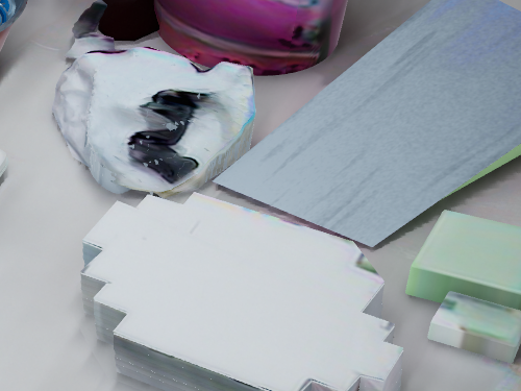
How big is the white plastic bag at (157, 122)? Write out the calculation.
Real span ≈ 25.4 cm
Edge pixels: (53, 113), (253, 131)
Apparent span = √((253 − 53)² + (131 − 113)²) = 201 px
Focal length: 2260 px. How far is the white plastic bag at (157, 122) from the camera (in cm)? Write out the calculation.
Depth = focal length × real span / apparent span = 2260 × 25.4 / 201 = 285.6 cm
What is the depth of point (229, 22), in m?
2.930
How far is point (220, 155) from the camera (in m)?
2.787
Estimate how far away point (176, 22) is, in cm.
298.6
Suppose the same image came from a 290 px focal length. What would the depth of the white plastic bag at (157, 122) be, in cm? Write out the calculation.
Depth = focal length × real span / apparent span = 290 × 25.4 / 201 = 36.6 cm
